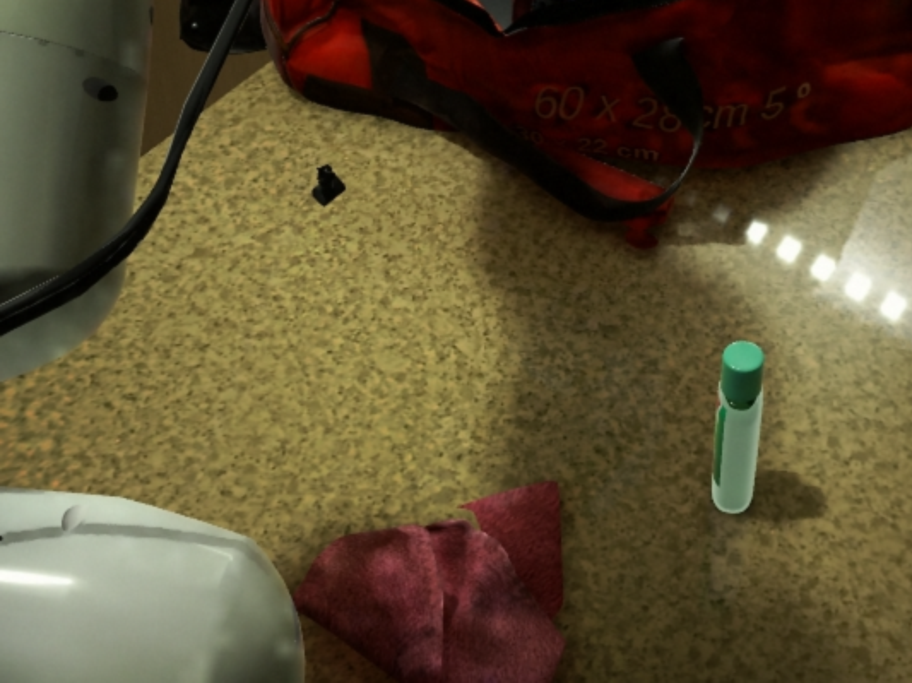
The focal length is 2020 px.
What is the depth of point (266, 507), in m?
1.151
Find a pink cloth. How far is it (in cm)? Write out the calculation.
Position in the image: (500, 560)
Endpoints: (294, 593), (562, 581)
Size in pixels = sqrt((562 - 294)^2 + (593 - 581)^2) = 268 px
Real size ≈ 15.0 cm
Distance = focal length * real size / size in pixels = 2020 * 15.0 / 268 = 113.1 cm
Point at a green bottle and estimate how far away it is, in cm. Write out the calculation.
Position in the image: (740, 476)
Endpoints: (713, 446), (757, 450)
Size in pixels = sqrt((757 - 713)^2 + (450 - 446)^2) = 44 px
Real size ≈ 2.4 cm
Distance = focal length * real size / size in pixels = 2020 * 2.4 / 44 = 110.2 cm
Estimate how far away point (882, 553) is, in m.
1.129
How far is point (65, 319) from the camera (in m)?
0.646
